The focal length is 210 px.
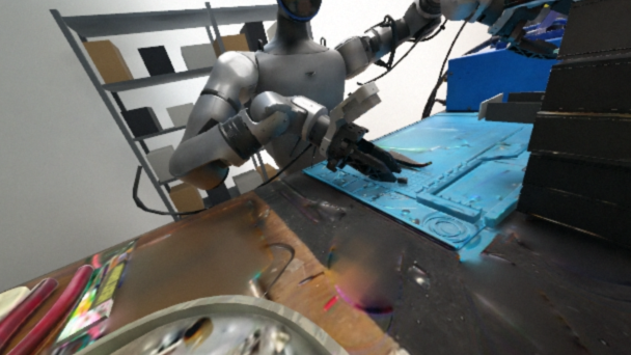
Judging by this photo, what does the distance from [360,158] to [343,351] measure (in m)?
0.230

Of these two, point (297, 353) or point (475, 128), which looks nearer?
point (297, 353)

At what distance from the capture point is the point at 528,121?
21.0cm

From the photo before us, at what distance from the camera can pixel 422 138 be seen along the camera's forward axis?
44.9cm

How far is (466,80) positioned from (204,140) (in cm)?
60.9

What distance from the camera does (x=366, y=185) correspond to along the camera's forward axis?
313mm

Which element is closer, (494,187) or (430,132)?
(494,187)

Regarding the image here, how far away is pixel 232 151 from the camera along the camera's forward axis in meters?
0.289

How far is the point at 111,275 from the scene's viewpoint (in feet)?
0.800

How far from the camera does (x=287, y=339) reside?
0.106 m

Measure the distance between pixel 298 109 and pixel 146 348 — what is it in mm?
285

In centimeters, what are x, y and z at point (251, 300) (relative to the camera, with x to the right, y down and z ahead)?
(-3.8, 7.2, 12.2)

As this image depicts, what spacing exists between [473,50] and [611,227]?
0.599 metres

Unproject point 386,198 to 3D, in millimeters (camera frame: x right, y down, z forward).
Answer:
(92, 27, 274)

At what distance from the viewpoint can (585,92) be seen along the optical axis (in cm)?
14.0

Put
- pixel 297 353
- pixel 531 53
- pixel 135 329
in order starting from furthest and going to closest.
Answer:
pixel 531 53, pixel 135 329, pixel 297 353

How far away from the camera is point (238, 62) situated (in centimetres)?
36.5
